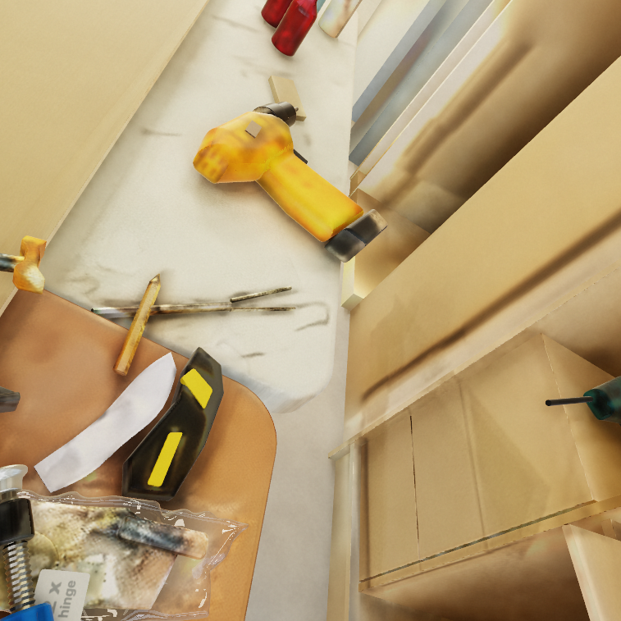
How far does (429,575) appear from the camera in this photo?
100.7 cm

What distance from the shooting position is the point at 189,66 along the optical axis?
67.1cm

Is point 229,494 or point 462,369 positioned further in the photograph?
point 462,369

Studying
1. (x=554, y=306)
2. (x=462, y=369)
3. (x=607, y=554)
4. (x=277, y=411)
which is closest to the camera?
(x=277, y=411)

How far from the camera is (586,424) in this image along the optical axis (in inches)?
35.10

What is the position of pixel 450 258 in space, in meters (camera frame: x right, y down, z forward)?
(0.407, -0.150, 1.457)

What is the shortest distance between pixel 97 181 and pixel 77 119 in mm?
56

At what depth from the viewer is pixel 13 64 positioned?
0.45 metres

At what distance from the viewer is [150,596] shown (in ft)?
0.91

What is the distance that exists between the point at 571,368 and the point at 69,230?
0.93 metres

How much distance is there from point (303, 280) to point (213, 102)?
0.28 meters

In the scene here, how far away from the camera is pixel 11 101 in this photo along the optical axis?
420 millimetres

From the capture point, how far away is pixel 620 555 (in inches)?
27.39

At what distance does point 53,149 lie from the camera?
1.368 feet

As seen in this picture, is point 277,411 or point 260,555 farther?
point 260,555

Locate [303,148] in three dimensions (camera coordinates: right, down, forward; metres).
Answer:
(-0.010, -0.234, 0.727)

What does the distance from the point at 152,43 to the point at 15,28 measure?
0.527 feet

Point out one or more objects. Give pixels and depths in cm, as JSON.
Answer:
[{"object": "yellow cordless drill", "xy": [246, 134], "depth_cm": 56.2}, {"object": "yellow black utility knife", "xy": [179, 427], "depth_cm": 34.1}]
